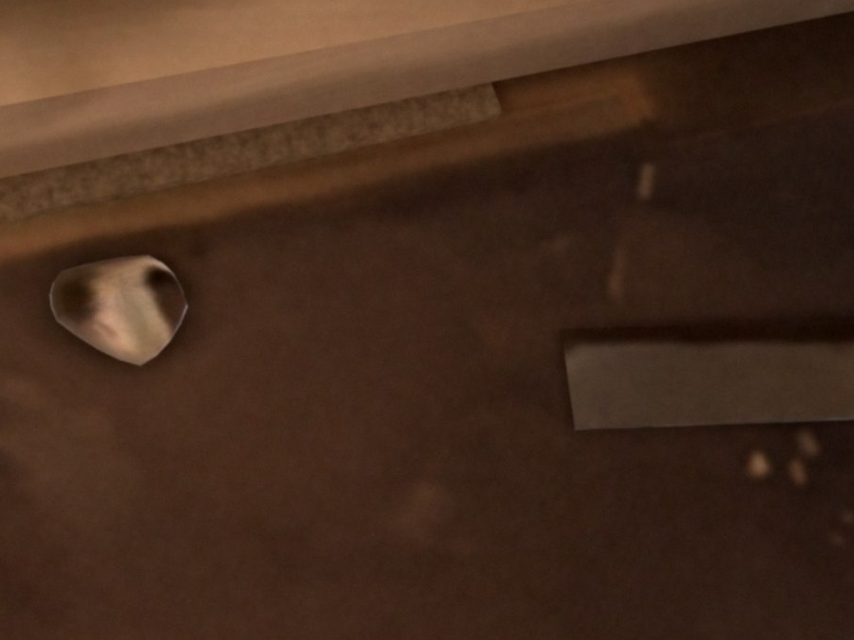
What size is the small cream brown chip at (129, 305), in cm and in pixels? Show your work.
True size ≈ 2.9 cm
Opposite edges: (69, 268), (174, 333)
Apparent size = √((174 - 69)² + (333 - 268)²) = 123 px
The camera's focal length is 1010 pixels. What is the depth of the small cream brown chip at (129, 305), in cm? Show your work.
Depth = focal length × true size / apparent size = 1010 × 2.9 / 123 = 23.8 cm
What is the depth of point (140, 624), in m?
0.236
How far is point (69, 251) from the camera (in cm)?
25.6
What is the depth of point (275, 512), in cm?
24.8
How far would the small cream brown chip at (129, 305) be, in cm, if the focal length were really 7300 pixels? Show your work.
Depth = focal length × true size / apparent size = 7300 × 2.9 / 123 = 172.1 cm
